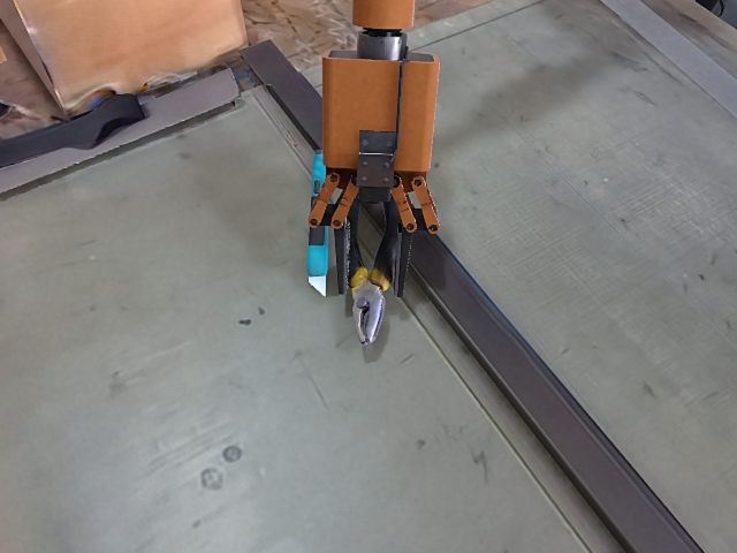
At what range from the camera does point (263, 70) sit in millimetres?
708

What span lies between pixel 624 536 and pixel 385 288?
267 mm

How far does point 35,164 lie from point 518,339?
1.764 ft

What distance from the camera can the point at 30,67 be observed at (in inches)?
29.30

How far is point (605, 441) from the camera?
0.472 m

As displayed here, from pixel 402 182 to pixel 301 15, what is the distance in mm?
480

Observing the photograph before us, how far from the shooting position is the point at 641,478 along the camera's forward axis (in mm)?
457

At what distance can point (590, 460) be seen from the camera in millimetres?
464

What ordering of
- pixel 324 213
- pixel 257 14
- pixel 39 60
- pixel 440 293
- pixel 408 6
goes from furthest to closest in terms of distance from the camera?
1. pixel 257 14
2. pixel 39 60
3. pixel 440 293
4. pixel 324 213
5. pixel 408 6

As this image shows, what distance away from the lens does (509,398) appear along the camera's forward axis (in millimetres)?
498

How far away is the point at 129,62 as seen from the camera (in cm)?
68.4

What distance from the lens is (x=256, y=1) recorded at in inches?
33.02

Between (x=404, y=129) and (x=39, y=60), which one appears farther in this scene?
(x=39, y=60)

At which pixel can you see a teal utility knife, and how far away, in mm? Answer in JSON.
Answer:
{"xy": [316, 279], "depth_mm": 566}

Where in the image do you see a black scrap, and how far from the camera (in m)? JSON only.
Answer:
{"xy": [111, 116], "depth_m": 0.676}

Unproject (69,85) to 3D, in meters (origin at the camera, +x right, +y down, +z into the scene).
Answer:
(-0.338, -0.216, 0.663)

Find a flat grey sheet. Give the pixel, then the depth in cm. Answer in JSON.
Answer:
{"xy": [192, 96], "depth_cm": 70.1}

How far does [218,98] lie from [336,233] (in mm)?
301

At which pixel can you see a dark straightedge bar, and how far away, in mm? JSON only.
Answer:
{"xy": [633, 502], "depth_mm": 447}

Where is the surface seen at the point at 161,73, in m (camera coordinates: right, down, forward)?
(-0.253, -0.249, 0.716)
